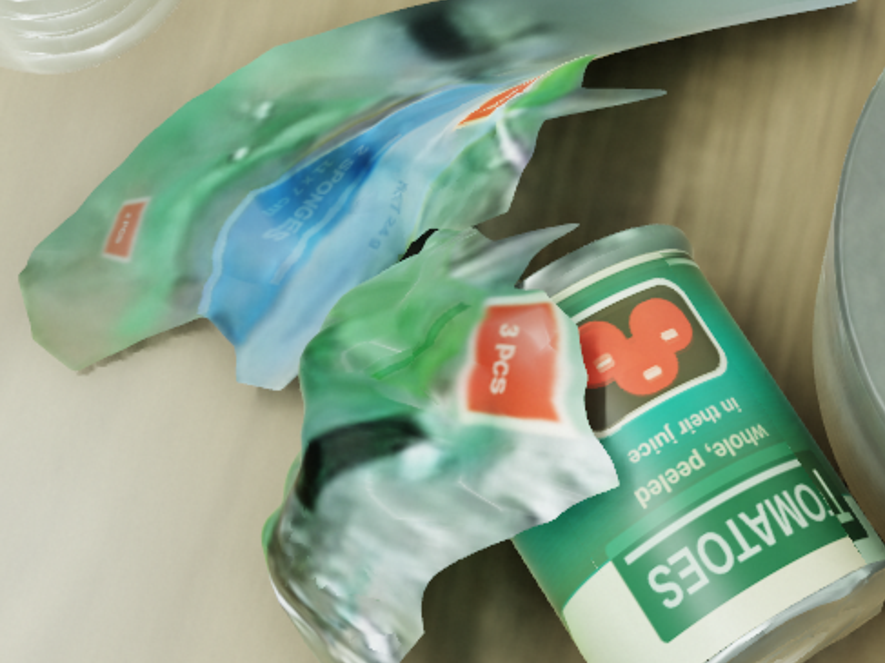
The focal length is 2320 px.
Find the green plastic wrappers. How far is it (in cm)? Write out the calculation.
Location: (397, 444)
Edge pixels: (267, 569), (568, 316)
Apparent size = √((568 − 267)² + (569 − 316)²) = 393 px
Actual size ≈ 5.7 cm
Distance = focal length × actual size / apparent size = 2320 × 5.7 / 393 = 33.6 cm
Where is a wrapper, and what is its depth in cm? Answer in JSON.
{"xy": [180, 231], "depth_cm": 37.5}
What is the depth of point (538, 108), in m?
0.342
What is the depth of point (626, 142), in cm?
38.4
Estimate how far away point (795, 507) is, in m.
0.320
